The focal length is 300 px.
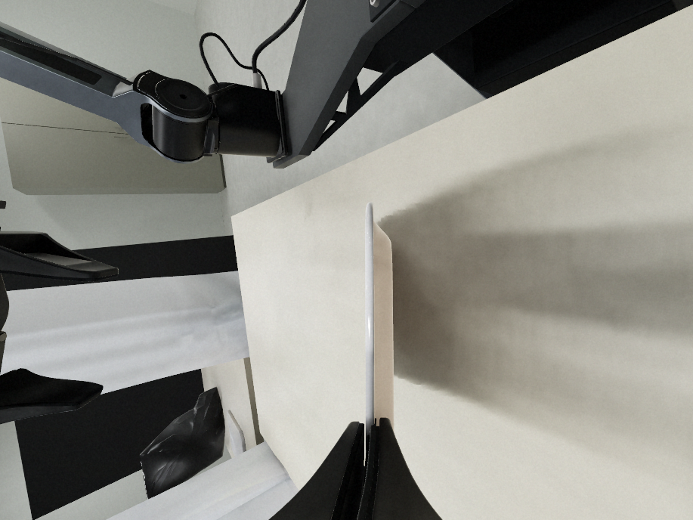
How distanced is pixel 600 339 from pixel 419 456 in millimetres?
266

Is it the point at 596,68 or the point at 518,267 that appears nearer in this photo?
the point at 596,68

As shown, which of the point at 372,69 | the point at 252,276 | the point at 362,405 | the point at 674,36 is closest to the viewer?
the point at 674,36

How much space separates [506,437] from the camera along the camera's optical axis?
24.5 cm

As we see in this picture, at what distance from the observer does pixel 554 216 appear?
18.1 cm

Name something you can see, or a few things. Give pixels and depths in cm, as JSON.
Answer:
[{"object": "white tray", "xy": [378, 264], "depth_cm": 12.1}]

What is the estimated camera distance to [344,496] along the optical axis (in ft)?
0.27

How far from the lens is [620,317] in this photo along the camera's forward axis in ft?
0.52

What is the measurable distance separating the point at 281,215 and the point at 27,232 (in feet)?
1.26

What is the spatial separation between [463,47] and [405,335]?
0.58 meters

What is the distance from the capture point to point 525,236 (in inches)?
7.88

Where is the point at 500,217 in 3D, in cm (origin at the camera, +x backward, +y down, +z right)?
(-21.5, -3.5, 12.5)

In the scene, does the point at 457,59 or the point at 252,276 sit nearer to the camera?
the point at 457,59

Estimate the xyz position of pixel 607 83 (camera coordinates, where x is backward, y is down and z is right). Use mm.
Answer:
(-143, -104, 154)

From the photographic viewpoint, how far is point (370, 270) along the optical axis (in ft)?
0.36

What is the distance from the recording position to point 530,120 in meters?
0.18

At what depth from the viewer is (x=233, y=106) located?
423 millimetres

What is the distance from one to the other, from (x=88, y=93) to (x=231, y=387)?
1.25 m
